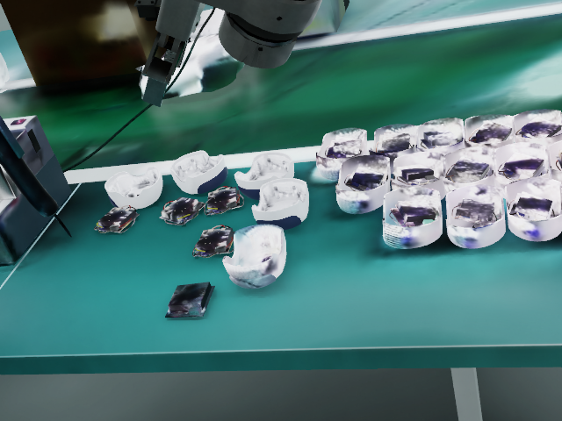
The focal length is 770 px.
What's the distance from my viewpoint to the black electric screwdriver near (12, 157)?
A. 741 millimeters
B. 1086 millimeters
B. 1086 millimeters
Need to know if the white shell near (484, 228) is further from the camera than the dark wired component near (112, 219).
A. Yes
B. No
B. No
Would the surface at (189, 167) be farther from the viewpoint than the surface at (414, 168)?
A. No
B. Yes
B. Yes
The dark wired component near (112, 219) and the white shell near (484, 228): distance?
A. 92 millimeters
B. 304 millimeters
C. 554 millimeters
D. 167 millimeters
C. 554 millimeters
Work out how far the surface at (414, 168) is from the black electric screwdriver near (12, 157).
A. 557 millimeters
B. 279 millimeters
A. 557 millimeters
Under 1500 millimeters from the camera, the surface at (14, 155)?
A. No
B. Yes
B. Yes
